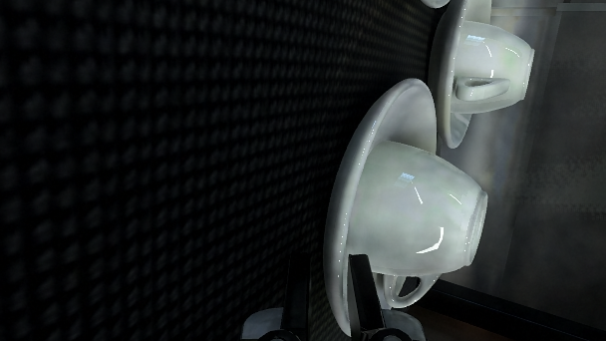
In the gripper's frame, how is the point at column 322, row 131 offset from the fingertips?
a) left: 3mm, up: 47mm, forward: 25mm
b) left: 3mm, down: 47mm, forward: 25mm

a

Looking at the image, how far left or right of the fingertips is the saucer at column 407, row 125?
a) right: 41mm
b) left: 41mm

a

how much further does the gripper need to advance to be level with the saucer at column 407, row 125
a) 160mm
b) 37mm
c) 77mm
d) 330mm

c

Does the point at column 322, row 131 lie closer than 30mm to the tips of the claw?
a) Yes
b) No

b

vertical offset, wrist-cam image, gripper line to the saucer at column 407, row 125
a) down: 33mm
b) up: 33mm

b

